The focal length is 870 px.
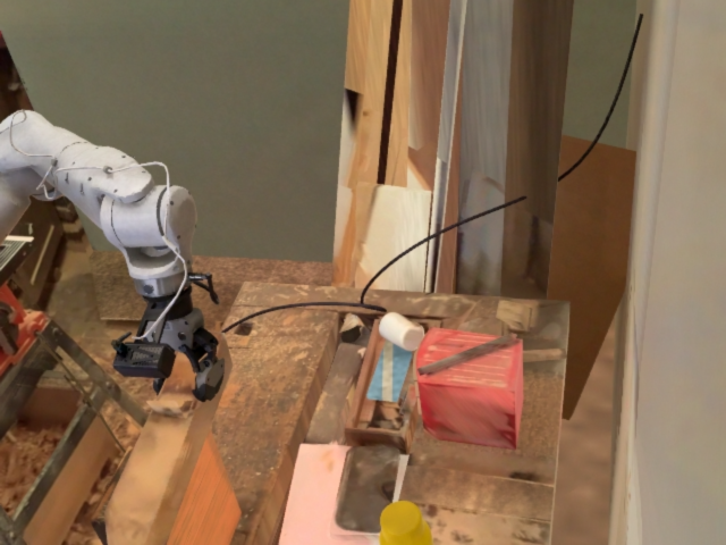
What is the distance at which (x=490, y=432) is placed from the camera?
1.389m

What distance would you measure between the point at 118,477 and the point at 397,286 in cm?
72.3

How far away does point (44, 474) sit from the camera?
7.185 feet

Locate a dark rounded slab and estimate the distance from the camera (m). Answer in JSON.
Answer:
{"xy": [361, 497], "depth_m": 1.383}

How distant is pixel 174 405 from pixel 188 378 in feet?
0.231

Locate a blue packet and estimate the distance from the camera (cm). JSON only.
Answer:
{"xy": [383, 377], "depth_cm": 155.8}

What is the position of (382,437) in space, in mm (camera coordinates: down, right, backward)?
(275, 33, -1455)

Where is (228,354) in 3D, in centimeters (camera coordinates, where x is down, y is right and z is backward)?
(11.8, -19.3, -125.1)

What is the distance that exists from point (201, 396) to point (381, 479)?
15.73 inches

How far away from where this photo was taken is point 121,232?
107.6cm

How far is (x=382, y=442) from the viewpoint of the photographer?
4.799 feet

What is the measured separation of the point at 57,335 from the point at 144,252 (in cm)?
125.1

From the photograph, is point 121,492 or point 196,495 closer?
point 121,492

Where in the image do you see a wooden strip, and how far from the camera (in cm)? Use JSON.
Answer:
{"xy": [547, 353], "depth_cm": 154.0}

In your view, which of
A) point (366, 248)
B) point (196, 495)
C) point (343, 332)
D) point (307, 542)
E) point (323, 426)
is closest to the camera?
point (196, 495)

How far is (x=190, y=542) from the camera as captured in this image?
3.935 ft

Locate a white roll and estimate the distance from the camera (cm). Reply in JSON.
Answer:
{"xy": [404, 333], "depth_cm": 157.3}

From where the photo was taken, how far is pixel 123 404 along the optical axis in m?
2.452

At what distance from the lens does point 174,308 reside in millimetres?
1114

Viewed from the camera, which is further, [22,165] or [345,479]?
[345,479]

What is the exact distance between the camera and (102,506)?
143.8 centimetres
